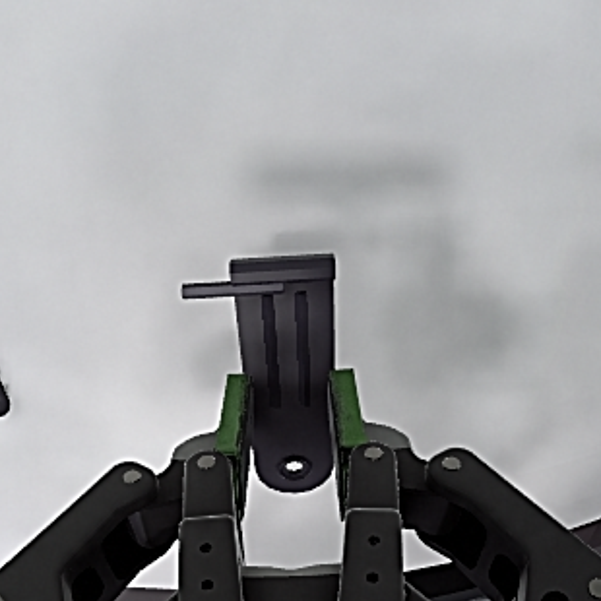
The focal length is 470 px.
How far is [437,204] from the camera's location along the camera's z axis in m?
0.212

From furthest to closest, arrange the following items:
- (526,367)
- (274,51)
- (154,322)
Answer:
(526,367)
(154,322)
(274,51)

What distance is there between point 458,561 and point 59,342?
0.722 feet

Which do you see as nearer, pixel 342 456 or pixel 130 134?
pixel 342 456

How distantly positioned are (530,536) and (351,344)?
164 millimetres

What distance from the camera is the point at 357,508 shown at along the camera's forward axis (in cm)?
9.5

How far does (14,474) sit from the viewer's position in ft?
0.935

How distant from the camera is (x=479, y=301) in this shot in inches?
9.35

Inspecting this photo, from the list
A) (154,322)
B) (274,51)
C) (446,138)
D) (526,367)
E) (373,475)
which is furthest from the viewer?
(526,367)

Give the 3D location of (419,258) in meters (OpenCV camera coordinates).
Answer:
(0.058, -0.020, 0.224)

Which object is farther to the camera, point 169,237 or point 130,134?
point 169,237

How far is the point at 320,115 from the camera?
0.190m

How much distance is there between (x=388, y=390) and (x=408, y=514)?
15.2 cm

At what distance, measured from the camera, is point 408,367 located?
254 millimetres

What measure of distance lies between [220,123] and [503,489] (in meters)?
0.171

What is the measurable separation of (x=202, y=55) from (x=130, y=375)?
0.169 meters

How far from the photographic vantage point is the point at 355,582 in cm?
7.6

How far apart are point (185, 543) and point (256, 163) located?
0.157 metres

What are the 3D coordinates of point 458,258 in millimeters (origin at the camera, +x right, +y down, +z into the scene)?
(79, -20, 225)

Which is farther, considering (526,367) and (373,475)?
(526,367)

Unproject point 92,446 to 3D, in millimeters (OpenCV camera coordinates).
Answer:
(-131, 95, 272)

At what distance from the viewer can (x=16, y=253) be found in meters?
0.209

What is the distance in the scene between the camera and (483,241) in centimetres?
22.2
